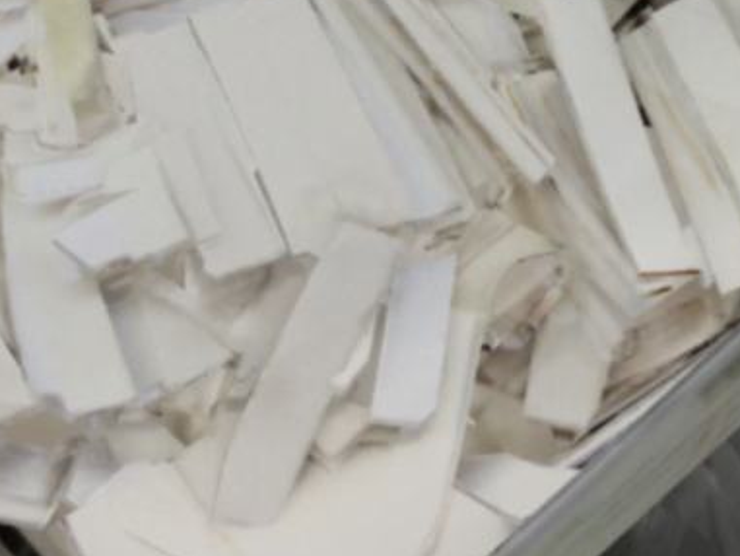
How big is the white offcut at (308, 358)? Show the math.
Physical span ≈ 10.4 cm
Opposite edges: (231, 530), (367, 229)
Apparent span = √((367 − 231)² + (530 − 229)²) = 330 px
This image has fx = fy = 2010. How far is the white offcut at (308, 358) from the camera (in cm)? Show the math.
Depth = focal length × physical span / apparent span = 2010 × 10.4 / 330 = 63.3 cm
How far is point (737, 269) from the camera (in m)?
0.629
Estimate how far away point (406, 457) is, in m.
0.626
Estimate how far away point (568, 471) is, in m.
0.592
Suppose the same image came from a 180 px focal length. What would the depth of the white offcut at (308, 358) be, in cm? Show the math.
Depth = focal length × physical span / apparent span = 180 × 10.4 / 330 = 5.7 cm
